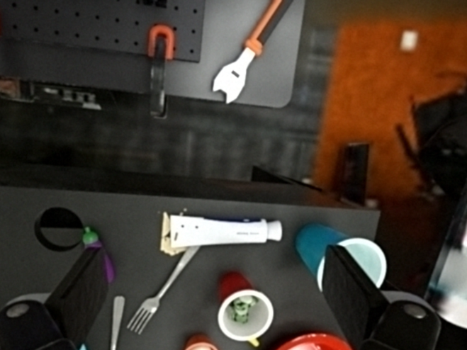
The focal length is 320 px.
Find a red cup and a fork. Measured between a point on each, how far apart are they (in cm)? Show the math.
Red cup: at (230, 328), depth ~ 47.4 cm
Fork: at (152, 305), depth ~ 54.2 cm
Gap in the image plane ~ 12.7 cm
Depth gap = 54.2 - 47.4 = 6.8 cm
Distance = sqrt(gap in the image plane**2 + depth gap**2) = sqrt(12.7**2 + 6.8**2) = 14.4 cm
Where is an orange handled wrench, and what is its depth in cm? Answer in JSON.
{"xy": [228, 79], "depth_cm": 45.9}
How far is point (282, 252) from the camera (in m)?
0.554
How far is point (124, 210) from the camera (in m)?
0.501
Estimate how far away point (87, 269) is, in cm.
10.9
